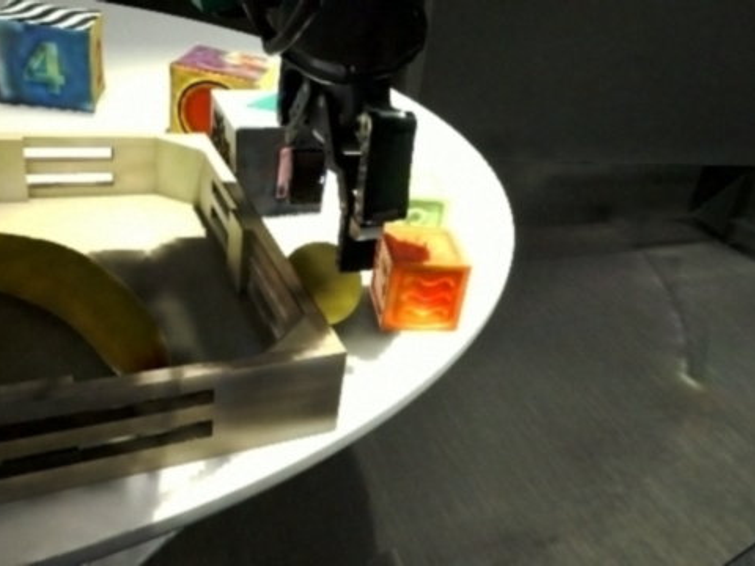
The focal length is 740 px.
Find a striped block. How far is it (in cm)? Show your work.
Position in the image: (66, 44)
Opposite edges: (41, 106), (52, 5)
Size in the image = √((52 − 41)² + (106 − 5)²) = 102 px
True size ≈ 9.8 cm
Distance from the camera = focal length × true size ÷ size in the image = 740 × 9.8 ÷ 102 = 71.1 cm
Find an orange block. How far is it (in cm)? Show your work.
Position in the image: (412, 283)
Opposite edges: (418, 329), (422, 226)
Size in the image = √((422 − 418)² + (329 − 226)²) = 103 px
True size ≈ 7.3 cm
Distance from the camera = focal length × true size ÷ size in the image = 740 × 7.3 ÷ 103 = 52.4 cm
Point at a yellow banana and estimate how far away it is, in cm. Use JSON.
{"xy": [128, 324], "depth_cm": 38.8}
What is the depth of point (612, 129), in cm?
216.6
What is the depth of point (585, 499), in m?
1.445
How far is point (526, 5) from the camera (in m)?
1.811
